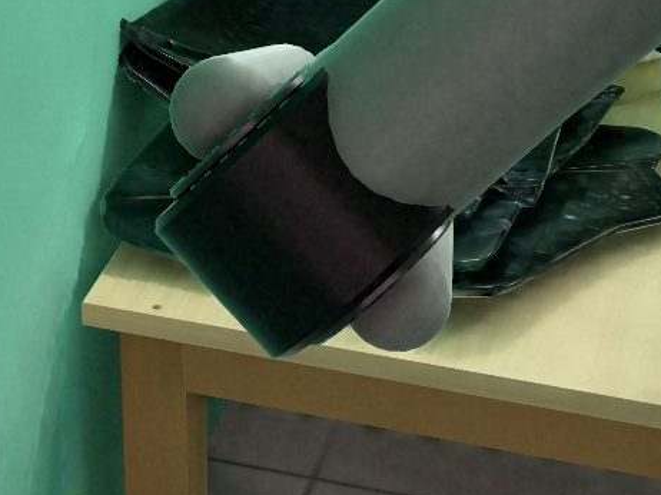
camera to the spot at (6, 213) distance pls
116.4 cm

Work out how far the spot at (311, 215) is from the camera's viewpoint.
71.4 cm

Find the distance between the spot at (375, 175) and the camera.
71.6 cm

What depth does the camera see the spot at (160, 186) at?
131.0 cm

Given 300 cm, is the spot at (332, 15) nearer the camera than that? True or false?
True

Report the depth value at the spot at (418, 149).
71.2 cm

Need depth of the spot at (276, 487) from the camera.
161.4 cm

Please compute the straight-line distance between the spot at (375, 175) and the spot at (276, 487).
91.9 cm

